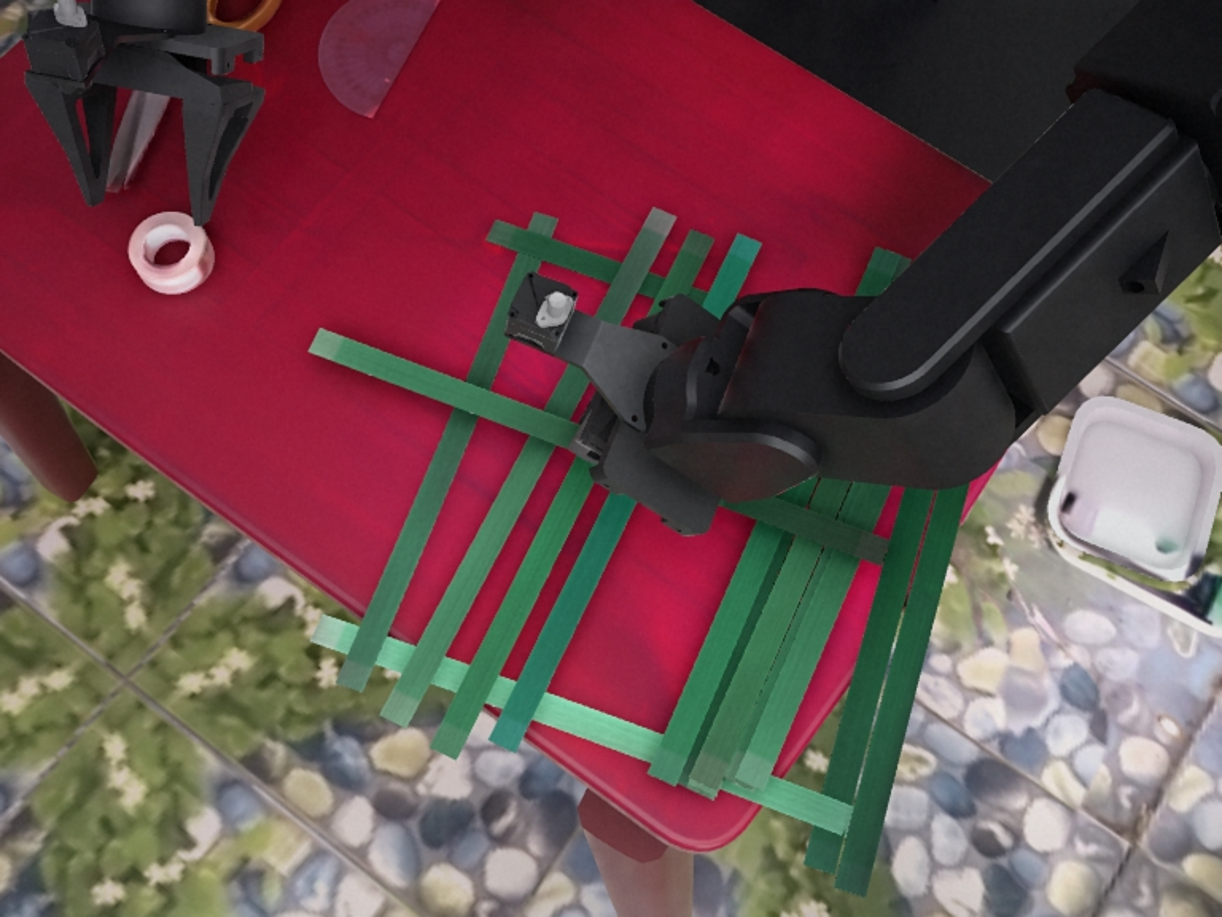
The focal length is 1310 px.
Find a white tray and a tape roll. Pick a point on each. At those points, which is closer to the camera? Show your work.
White tray: pixel (1109, 465), depth ~ 126.3 cm
Tape roll: pixel (145, 244), depth ~ 75.0 cm
Compare the depths: 75.0 < 126.3
Closer: tape roll
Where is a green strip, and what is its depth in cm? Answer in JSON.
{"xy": [551, 422], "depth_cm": 71.6}
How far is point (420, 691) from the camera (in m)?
0.678
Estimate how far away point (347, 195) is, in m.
0.784
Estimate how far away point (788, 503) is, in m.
0.705
